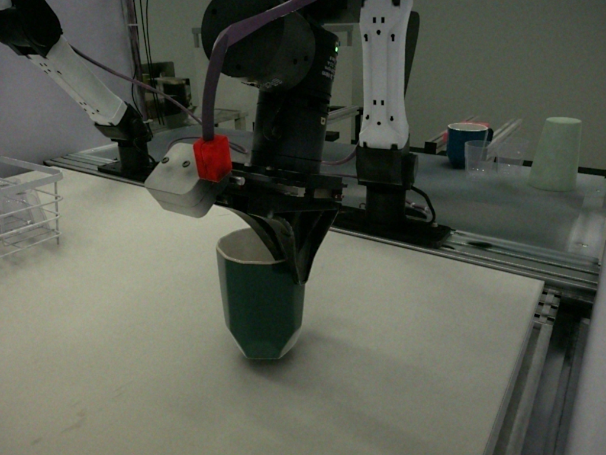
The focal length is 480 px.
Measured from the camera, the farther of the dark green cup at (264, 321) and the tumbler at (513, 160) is the tumbler.
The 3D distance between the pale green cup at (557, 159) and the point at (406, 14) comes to 19.4 inches.
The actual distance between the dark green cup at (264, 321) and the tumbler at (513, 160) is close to 30.2 inches.
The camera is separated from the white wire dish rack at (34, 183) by 25.8 inches.
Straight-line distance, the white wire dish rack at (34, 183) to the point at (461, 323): 23.0 inches.
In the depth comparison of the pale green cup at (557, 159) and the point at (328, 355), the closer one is the point at (328, 355).
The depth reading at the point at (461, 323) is 20.9 inches.
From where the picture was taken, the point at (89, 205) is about 35.6 inches away.
